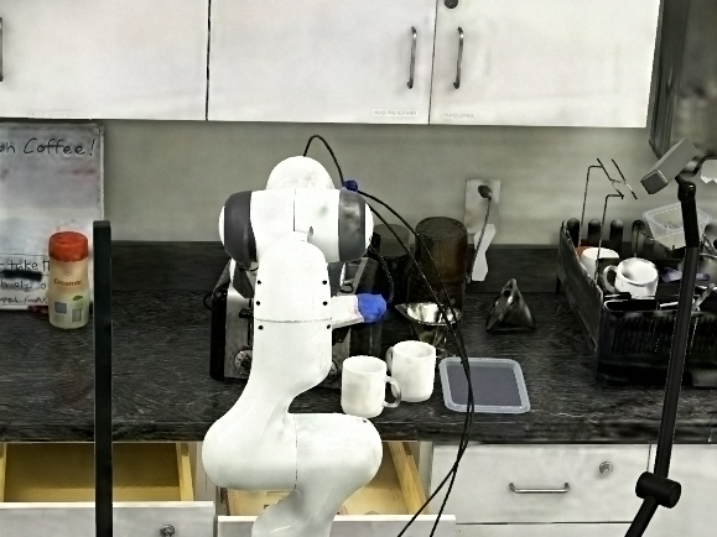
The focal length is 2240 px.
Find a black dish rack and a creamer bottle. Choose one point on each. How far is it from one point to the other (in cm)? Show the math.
Black dish rack: pixel (575, 290), depth ≈ 433.4 cm
Creamer bottle: pixel (62, 311), depth ≈ 422.5 cm
Gap in the image plane ≈ 97.5 cm
Depth gap = 433.4 − 422.5 = 10.9 cm
Distance = √(gap in the image plane² + depth gap²) = √(97.5² + 10.9²) = 98.1 cm
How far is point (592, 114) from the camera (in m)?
4.076
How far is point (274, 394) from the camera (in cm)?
313.5
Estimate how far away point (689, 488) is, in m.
4.109
